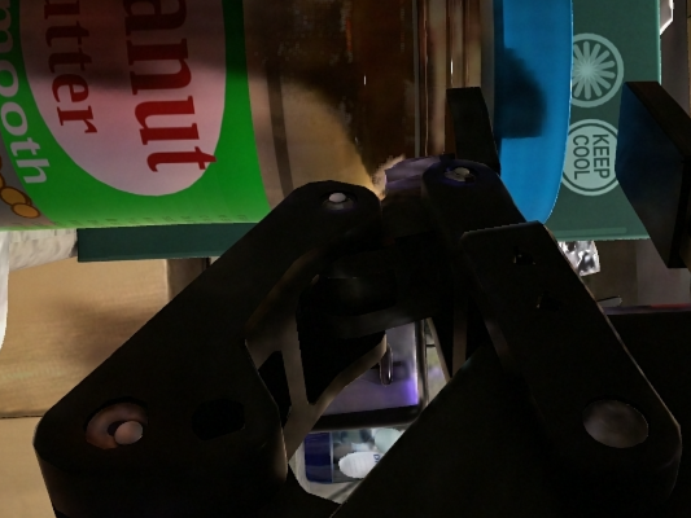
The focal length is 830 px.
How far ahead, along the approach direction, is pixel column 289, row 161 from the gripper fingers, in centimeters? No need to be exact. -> 2 cm from the fingertips.
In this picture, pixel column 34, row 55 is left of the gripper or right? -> From what I can see, left.
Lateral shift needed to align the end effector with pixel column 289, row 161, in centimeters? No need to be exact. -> About 6 cm to the left, I think.
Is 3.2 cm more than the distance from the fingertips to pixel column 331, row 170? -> No.
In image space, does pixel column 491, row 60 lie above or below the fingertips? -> In the 2D image, pixel column 491, row 60 is above the fingertips.
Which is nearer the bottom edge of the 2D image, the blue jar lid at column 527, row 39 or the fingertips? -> The fingertips are nearer the bottom of the 2D image than the blue jar lid at column 527, row 39.
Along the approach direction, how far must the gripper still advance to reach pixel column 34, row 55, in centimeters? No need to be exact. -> 2 cm along the approach axis.
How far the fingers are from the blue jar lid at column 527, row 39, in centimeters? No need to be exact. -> Around 2 cm, I'd say.
